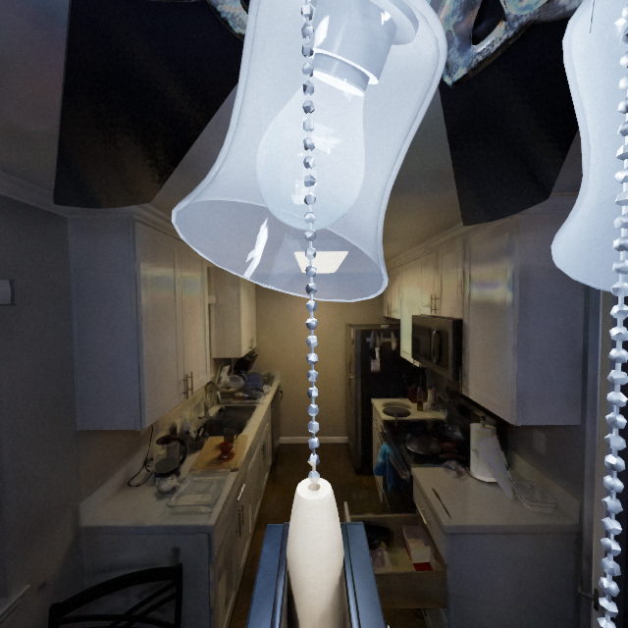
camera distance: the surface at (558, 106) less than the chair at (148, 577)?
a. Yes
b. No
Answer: a.
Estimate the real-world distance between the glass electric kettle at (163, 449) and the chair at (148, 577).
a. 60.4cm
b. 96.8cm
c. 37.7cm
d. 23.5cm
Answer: a.
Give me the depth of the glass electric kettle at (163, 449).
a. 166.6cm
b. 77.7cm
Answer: a.
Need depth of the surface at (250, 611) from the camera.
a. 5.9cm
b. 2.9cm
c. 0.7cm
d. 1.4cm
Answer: a.
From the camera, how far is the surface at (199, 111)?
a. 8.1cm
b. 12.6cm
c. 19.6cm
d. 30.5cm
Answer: d.
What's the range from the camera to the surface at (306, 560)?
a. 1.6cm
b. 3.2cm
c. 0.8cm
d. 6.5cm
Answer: d.
